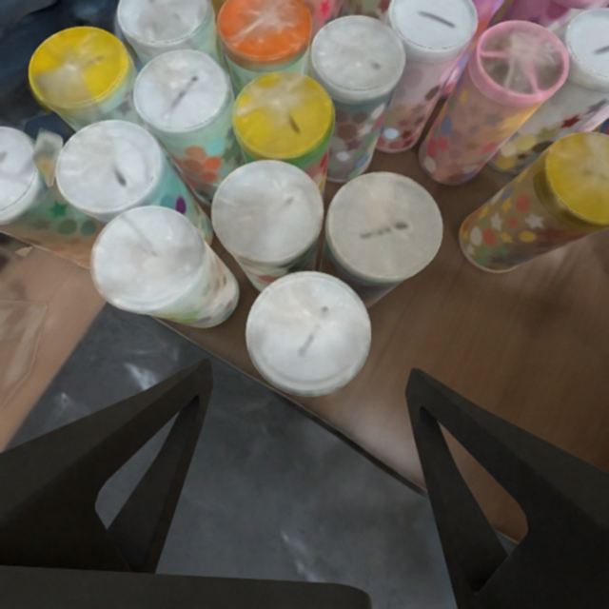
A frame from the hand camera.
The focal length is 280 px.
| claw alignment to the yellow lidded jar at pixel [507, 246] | right by 5.8 inches, up by 0.8 inches |
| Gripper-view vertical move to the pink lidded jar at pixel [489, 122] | up |
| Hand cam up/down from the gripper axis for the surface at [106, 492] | down |
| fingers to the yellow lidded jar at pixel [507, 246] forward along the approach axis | 4.8 inches |
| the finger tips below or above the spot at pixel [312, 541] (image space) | above |
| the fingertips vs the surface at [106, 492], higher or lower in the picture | higher |
